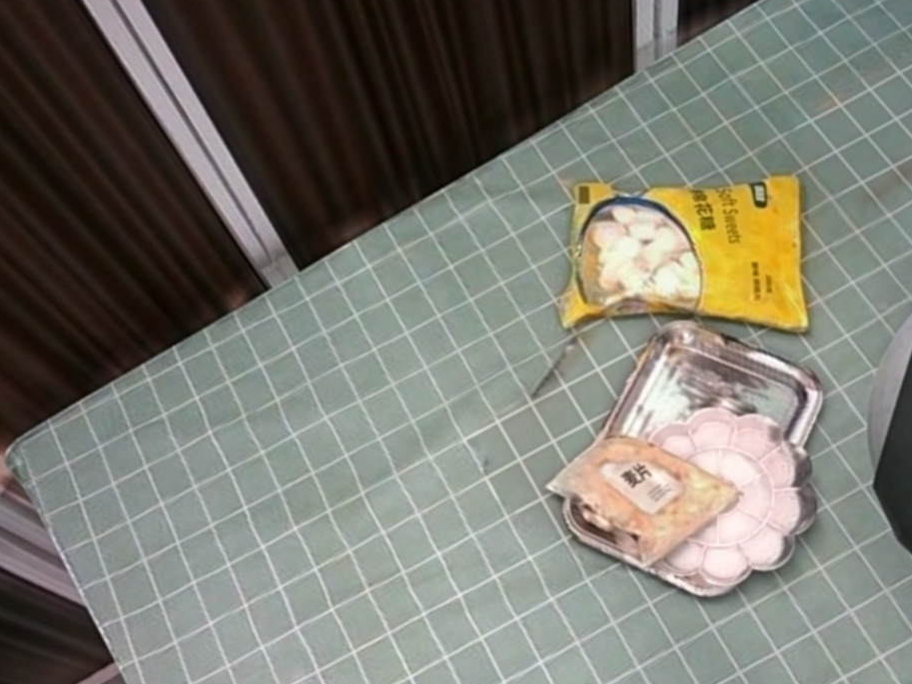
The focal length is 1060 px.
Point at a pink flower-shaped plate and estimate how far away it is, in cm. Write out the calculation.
Position in the image: (715, 451)
Edge pixels: (727, 409), (740, 581)
Size in the image = sqrt((740 - 727)^2 + (581 - 409)^2) = 172 px
Real size ≈ 16.9 cm
Distance from the camera = focal length * real size / size in the image = 1060 * 16.9 / 172 = 104.2 cm
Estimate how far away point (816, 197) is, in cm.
111.2
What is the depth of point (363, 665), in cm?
99.2
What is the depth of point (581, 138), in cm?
117.8
